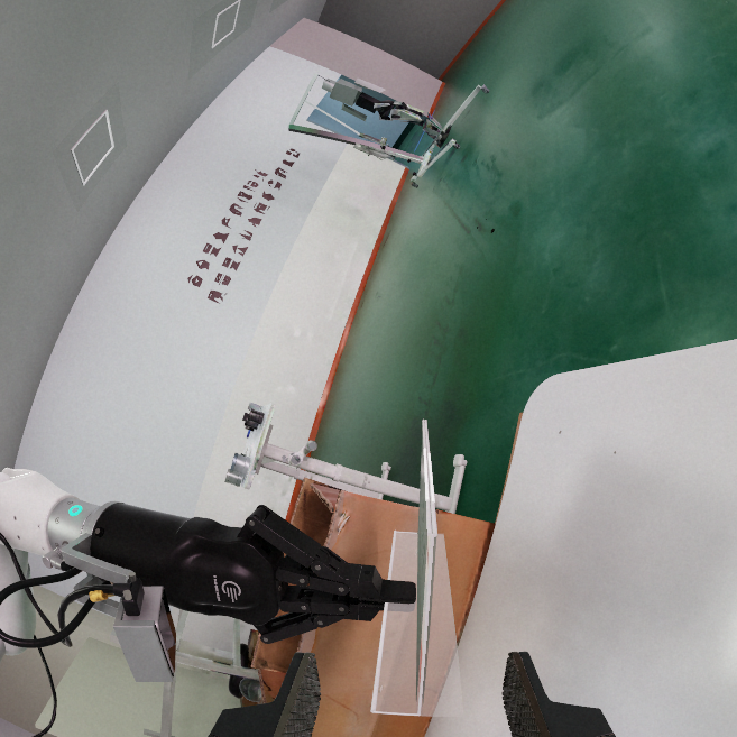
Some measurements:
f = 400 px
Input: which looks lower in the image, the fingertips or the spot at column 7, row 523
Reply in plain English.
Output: In the image, the fingertips appear lower than the spot at column 7, row 523.
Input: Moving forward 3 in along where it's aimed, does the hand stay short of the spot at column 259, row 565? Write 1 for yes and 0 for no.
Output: 1
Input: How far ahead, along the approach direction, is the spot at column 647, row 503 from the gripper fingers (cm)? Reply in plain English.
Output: The remaining forward travel before the fingers are even with the spot at column 647, row 503 is 21.4 cm.
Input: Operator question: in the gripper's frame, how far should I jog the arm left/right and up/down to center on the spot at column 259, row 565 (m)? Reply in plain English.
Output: The alignment correction needed for the spot at column 259, row 565 in gripper coordinates is 0.100 m to the left and 0.042 m down.
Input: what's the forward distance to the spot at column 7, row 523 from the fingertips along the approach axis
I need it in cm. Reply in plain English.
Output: Depth-wise, along the approach, the spot at column 7, row 523 lies in front of the fingers by 12.2 cm.
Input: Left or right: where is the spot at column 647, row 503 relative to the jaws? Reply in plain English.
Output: With the gripper as reference, the spot at column 647, row 503 sits to the right.
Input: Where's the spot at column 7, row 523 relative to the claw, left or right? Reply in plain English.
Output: The lateral correction needed for the spot at column 7, row 523 is to the left.
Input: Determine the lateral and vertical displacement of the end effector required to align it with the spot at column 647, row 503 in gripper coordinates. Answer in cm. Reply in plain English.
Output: The alignment correction needed for the spot at column 647, row 503 in gripper coordinates is 21.6 cm to the right and 3.0 cm down.
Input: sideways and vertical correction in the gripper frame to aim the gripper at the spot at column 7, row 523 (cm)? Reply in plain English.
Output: Aligning the claw with the spot at column 7, row 523 in the gripper's own frame takes 36.4 cm to the left and 4.4 cm down.
